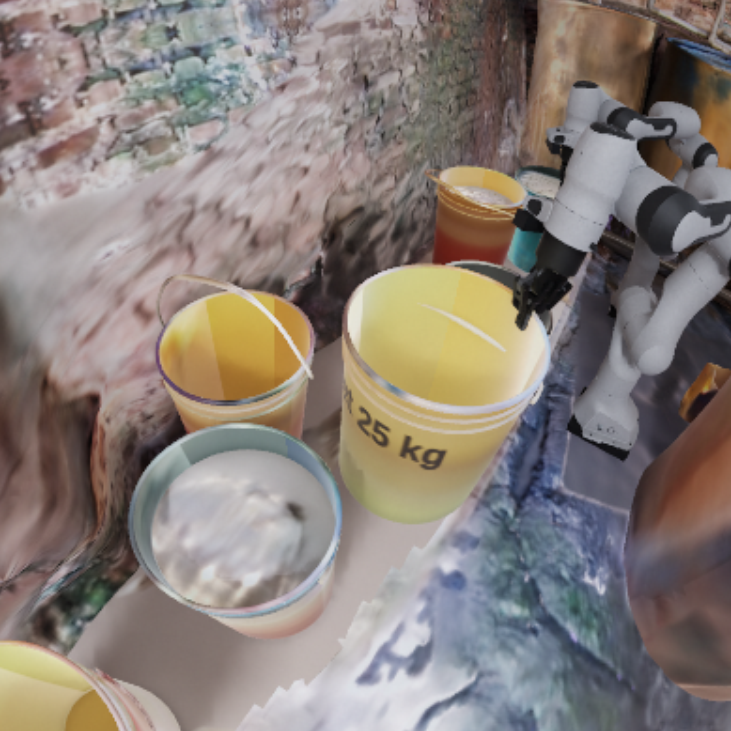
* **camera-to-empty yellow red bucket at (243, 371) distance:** 1.09 m
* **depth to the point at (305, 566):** 0.63 m
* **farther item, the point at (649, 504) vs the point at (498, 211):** the point at (498, 211)
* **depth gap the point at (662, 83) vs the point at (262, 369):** 0.42 m
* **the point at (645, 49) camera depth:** 1.47 m
